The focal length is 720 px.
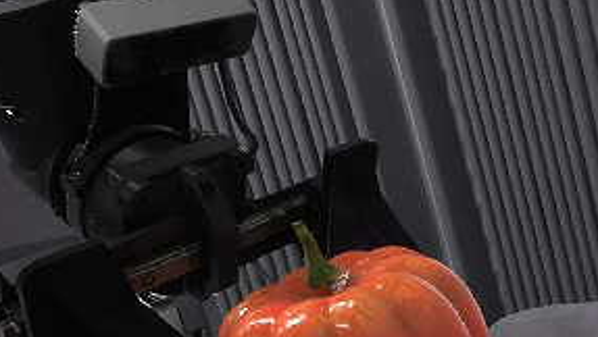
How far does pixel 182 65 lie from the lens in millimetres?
274

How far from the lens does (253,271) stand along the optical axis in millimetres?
1795

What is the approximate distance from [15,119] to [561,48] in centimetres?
116.3

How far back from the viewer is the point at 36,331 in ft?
0.709

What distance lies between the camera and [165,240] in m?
0.260

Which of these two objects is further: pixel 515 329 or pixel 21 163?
pixel 515 329

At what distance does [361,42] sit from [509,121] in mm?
362

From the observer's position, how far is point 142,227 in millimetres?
264

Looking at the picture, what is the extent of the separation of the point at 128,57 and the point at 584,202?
1.227m

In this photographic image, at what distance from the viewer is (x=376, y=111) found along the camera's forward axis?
60.83 inches

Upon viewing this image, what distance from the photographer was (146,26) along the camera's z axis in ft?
0.832

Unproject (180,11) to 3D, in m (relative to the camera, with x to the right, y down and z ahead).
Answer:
(-0.044, -0.058, 0.266)

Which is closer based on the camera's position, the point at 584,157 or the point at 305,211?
the point at 305,211

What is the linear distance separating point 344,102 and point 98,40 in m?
1.339

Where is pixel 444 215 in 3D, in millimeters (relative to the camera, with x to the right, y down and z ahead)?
(300, 97, 1478)

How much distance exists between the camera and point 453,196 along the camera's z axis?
1486mm

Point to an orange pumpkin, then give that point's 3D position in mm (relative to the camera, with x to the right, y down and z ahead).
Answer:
(409, 327), at (30, 43, 194)
